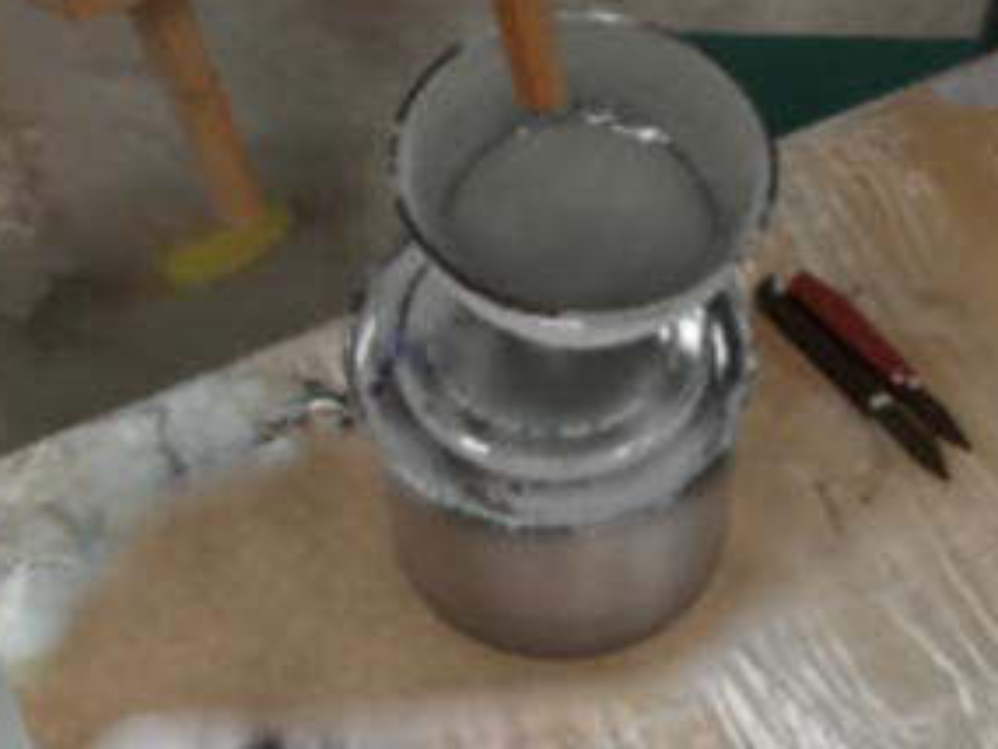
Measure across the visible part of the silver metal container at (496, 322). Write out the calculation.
Real size ≈ 12.8 cm
Edges: (354, 297), (759, 370)
Size in pixels = √((759 - 354)² + (370 - 297)²) = 412 px
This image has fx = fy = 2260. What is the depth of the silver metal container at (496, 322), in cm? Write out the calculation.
Depth = focal length · real size / size in pixels = 2260 · 12.8 / 412 = 70.2 cm
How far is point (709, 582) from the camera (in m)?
0.774
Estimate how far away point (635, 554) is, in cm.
70.3
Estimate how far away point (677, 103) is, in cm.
67.3
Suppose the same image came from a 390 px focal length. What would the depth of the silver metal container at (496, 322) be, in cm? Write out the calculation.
Depth = focal length · real size / size in pixels = 390 · 12.8 / 412 = 12.1 cm
